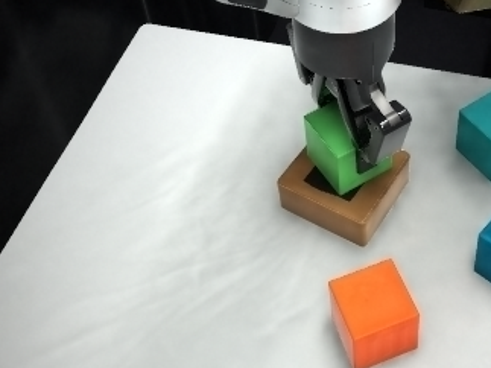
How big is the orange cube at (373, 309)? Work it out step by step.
True size ≈ 7.5 cm
Edges: (357, 270), (393, 358)
Size in the image = √((393 - 357)² + (358 - 270)²) = 95 px
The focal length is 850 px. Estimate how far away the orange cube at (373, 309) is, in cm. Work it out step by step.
Distance from the camera = focal length · true size / size in the image = 850 · 7.5 / 95 = 67.1 cm
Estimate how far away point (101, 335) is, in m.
0.686
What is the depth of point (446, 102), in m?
0.841
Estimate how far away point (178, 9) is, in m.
1.483
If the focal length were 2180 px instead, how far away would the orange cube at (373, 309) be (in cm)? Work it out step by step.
Distance from the camera = focal length · true size / size in the image = 2180 · 7.5 / 95 = 172.1 cm
